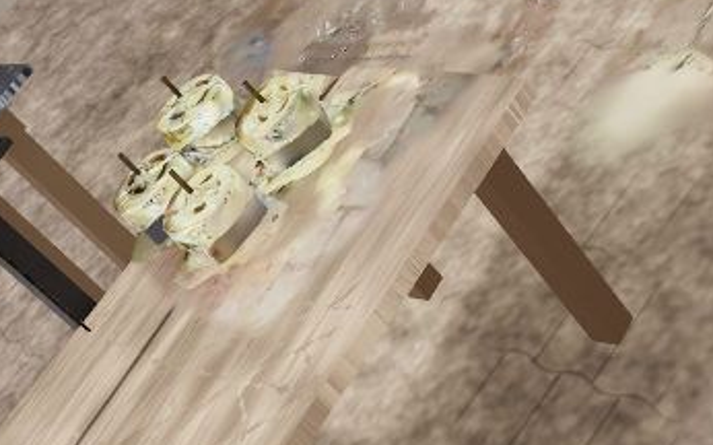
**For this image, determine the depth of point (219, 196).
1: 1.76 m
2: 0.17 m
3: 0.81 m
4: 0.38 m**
1

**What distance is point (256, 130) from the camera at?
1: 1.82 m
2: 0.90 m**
1

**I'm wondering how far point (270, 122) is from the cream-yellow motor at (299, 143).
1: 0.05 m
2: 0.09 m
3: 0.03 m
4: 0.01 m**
1

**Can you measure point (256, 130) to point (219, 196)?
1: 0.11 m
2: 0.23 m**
1

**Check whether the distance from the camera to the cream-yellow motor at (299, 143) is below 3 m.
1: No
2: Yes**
2

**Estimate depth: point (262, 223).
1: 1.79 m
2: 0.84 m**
1

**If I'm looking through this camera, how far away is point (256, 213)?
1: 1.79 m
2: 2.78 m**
1

